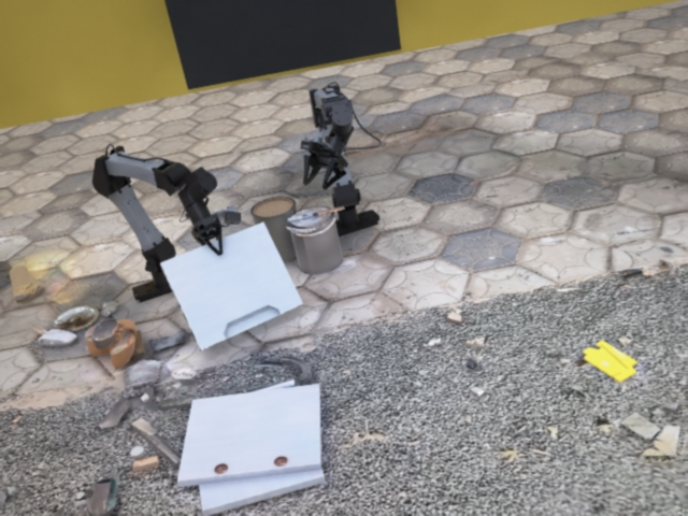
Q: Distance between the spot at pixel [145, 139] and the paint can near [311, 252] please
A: 5.8 feet
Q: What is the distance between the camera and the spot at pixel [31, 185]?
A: 11.0 feet
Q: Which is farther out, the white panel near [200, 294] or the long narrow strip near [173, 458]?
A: the white panel
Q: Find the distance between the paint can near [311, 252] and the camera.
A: 7.3 feet
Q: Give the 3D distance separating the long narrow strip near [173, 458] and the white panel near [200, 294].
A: 1.6 feet
